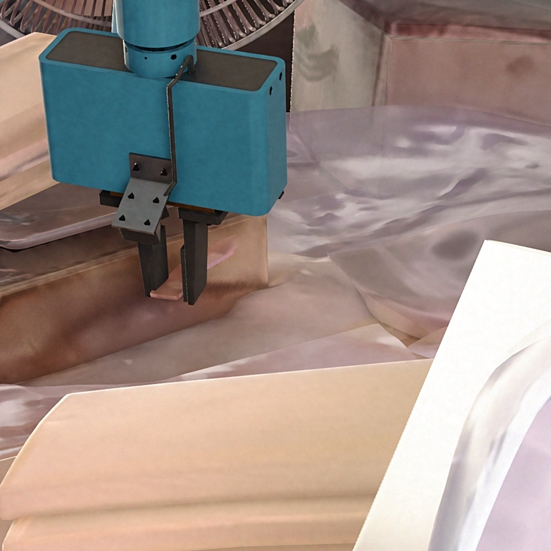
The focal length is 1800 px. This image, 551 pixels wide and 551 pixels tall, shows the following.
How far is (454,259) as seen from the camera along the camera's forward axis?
1416 mm

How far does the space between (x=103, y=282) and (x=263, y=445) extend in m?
0.358

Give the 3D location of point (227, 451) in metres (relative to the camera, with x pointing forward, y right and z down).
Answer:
(0.877, -0.023, 0.086)

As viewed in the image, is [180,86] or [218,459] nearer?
[218,459]

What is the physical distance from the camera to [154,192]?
1.070 meters

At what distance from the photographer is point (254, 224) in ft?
4.247

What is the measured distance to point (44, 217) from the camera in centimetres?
123.6

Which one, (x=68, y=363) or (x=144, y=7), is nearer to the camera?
(x=144, y=7)

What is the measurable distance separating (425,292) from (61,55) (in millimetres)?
395

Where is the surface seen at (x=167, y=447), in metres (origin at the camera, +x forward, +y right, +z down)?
(0.893, -0.053, 0.085)

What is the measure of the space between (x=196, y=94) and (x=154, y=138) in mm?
44

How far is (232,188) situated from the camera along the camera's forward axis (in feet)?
3.476

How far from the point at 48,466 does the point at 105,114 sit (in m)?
0.245

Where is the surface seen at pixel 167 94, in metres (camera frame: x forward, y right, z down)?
(1.038, -0.062, -0.104)

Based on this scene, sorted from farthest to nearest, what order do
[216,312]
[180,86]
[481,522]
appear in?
[216,312]
[180,86]
[481,522]

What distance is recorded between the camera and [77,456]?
0.908 meters

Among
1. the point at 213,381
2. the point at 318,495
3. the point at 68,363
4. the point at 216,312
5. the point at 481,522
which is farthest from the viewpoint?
the point at 216,312

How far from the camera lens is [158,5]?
39.66 inches

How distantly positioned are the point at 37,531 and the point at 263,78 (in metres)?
0.304

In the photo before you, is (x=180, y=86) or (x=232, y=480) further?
(x=180, y=86)

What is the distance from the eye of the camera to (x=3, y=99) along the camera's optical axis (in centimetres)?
125.4

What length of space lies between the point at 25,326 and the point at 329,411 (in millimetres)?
336

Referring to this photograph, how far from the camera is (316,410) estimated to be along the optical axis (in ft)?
2.940
